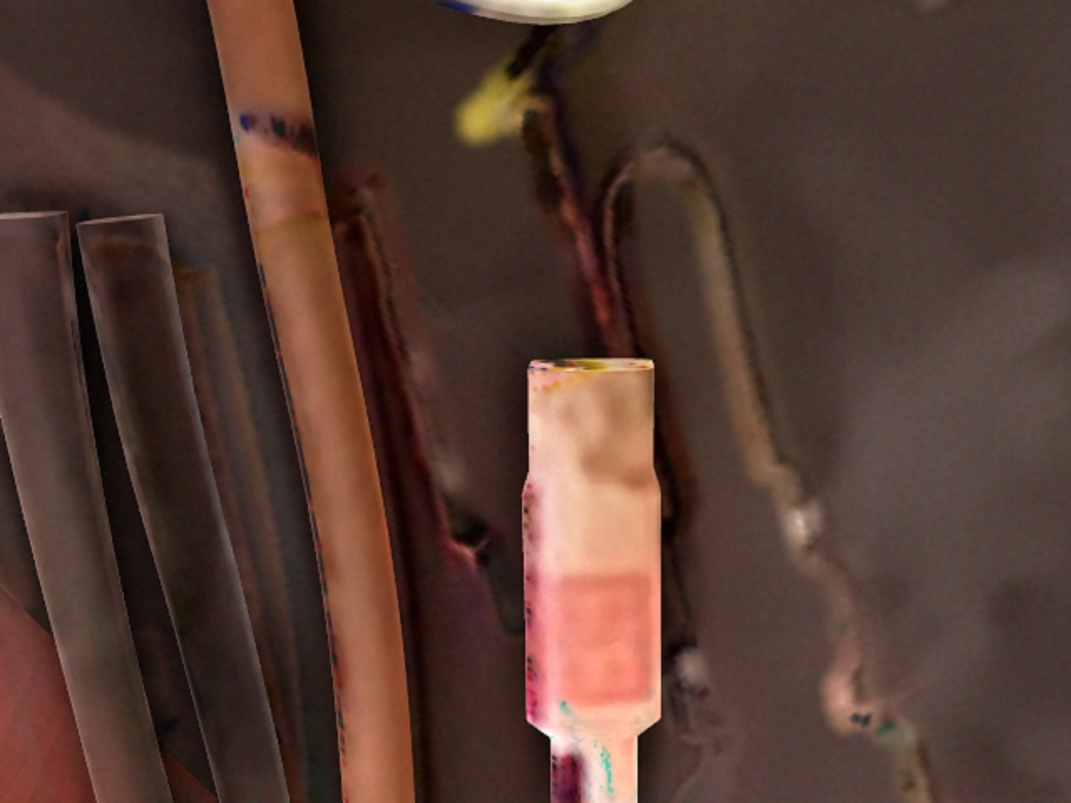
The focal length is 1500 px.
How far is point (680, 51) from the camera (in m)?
0.182
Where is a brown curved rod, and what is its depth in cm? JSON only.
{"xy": [275, 56], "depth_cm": 17.0}
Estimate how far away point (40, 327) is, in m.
0.174
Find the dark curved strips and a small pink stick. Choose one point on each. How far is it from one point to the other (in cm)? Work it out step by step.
Dark curved strips: at (230, 681), depth ≈ 18.5 cm
Small pink stick: at (588, 686), depth ≈ 18.6 cm
Offset across the image ≈ 4.4 cm
Depth offset = 18.6 − 18.5 = 0.1 cm
Total distance = √(offset across the image² + depth offset²) = √(4.4² + 0.1²) = 4.4 cm
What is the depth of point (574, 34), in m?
0.182
